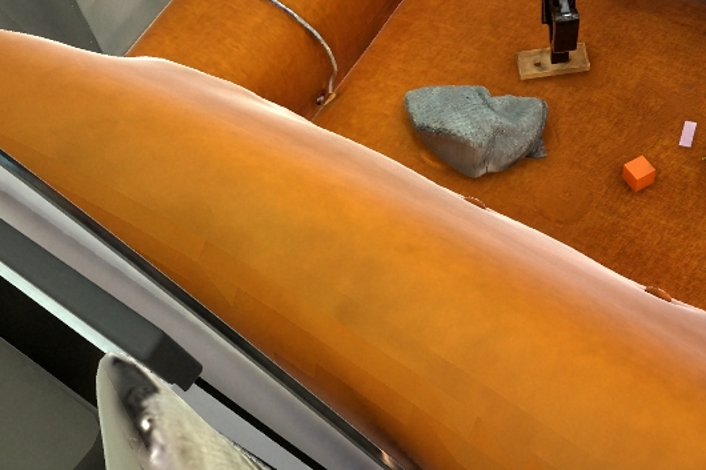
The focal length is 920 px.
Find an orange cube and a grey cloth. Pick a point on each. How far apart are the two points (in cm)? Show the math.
Orange cube: pixel (634, 177), depth ≈ 104.3 cm
Grey cloth: pixel (480, 120), depth ≈ 106.7 cm
Difference across the image ≈ 18.5 cm
Depth difference = 106.7 − 104.3 = 2.4 cm
Total distance = √(difference across the image² + depth difference²) = √(18.5² + 2.4²) = 18.7 cm
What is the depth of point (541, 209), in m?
1.078
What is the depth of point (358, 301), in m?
0.574
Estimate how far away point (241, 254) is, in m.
0.612
